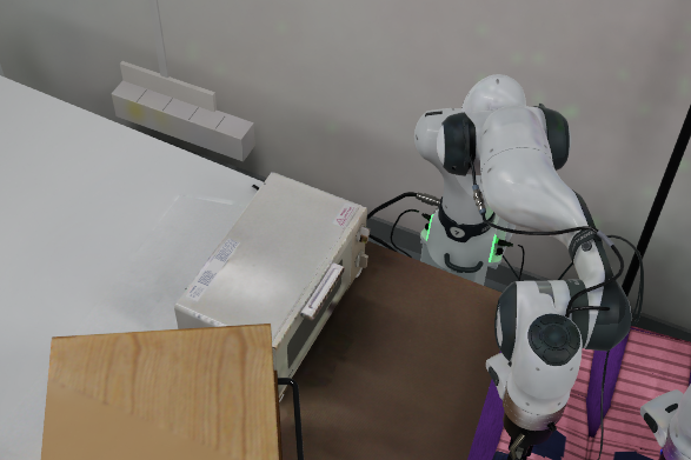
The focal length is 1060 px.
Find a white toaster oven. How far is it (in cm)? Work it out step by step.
Location: (309, 227)
Endpoints: (223, 236), (335, 310)
Size in pixels = √((335 − 223)² + (310 − 236)²) = 134 px
True size ≈ 26.6 cm
Depth = focal length × true size ÷ size in pixels = 1060 × 26.6 ÷ 134 = 210.4 cm
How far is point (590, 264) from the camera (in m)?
1.508
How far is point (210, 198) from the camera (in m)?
2.277
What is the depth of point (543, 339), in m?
1.379
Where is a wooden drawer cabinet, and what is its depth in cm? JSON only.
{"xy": [128, 445], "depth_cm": 154.8}
